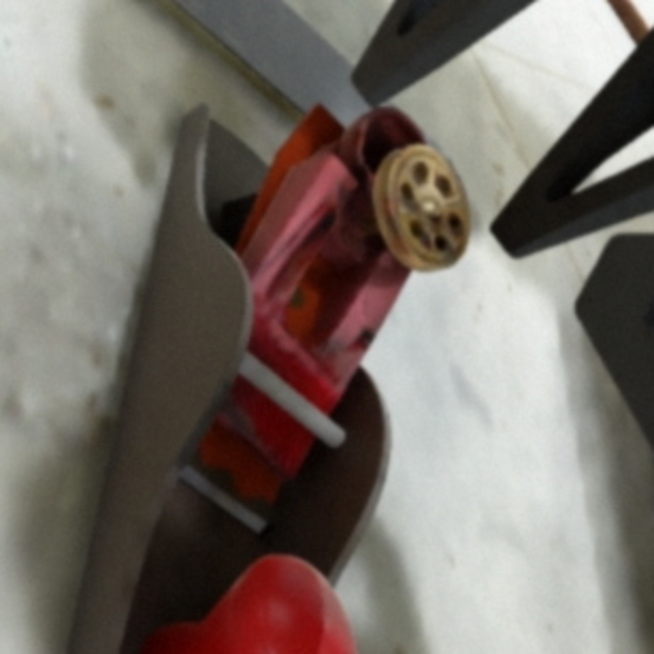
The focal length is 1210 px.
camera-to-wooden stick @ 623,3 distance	890 millimeters
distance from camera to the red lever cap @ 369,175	297 millimeters
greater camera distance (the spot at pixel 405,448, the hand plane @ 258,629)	the spot at pixel 405,448
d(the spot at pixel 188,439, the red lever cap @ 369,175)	97 millimeters
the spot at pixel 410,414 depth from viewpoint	356 millimeters
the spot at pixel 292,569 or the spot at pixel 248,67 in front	the spot at pixel 292,569
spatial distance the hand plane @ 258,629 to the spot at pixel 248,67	204 millimeters
